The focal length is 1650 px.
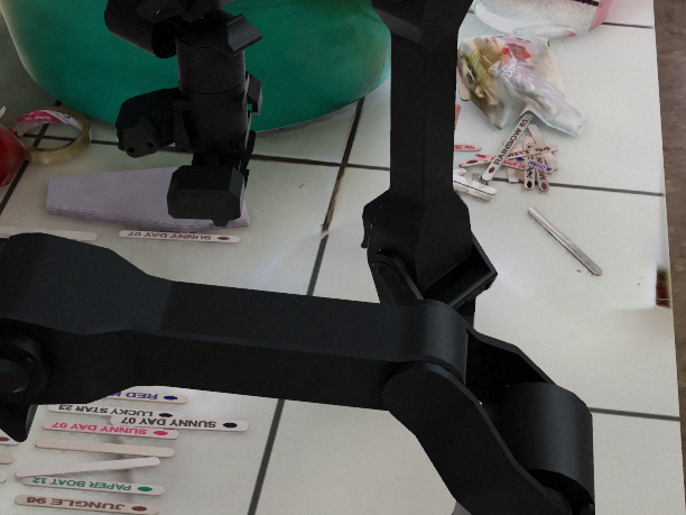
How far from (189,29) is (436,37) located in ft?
0.878

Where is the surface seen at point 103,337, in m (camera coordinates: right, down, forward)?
(-0.107, 0.036, 0.739)

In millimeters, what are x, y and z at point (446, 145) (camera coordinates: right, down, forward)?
(79, -86, 1257)

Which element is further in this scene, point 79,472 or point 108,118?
point 108,118

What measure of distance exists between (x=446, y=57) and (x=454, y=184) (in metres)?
0.395

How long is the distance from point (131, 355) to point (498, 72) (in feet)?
3.159

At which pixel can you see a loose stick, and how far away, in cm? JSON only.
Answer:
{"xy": [214, 240], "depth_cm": 152.8}

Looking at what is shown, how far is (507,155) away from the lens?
5.323 ft

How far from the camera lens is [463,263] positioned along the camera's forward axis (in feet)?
4.452

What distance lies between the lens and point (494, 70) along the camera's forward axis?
166.6 centimetres

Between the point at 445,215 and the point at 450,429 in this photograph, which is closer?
the point at 450,429

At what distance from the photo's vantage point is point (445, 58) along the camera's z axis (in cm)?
120.5

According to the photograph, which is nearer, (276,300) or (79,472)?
(276,300)

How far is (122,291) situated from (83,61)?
0.928 metres

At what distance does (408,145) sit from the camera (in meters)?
1.245

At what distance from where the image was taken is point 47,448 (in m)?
1.323

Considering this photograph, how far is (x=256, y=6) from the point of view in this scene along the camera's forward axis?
5.061 feet

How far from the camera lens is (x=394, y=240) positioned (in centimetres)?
128.8
